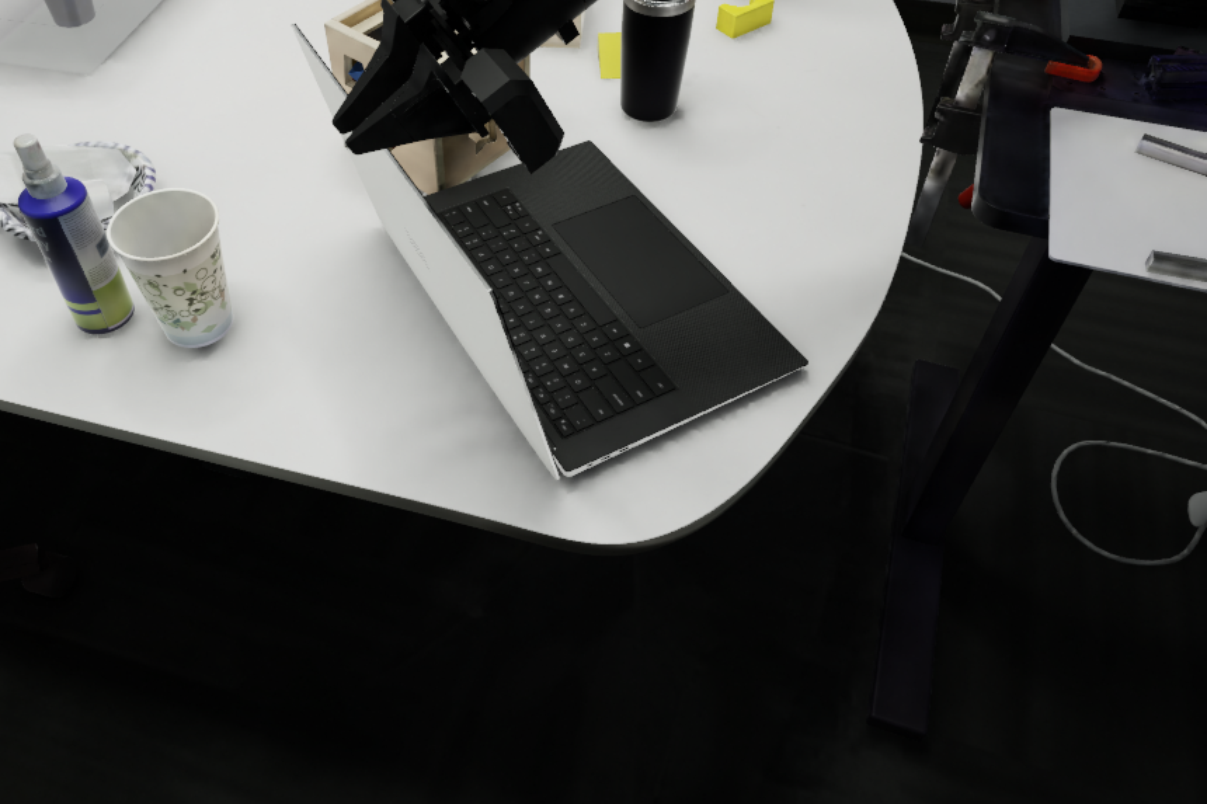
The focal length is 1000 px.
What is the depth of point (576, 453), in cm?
75.1
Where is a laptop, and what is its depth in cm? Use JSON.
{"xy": [635, 303], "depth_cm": 85.7}
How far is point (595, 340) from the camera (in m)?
0.829
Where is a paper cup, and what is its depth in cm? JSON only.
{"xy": [187, 246], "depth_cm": 86.0}
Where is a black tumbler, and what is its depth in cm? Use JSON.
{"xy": [644, 25], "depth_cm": 97.3}
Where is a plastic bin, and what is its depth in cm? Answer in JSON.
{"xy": [76, 13], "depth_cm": 109.0}
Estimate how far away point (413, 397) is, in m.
0.814
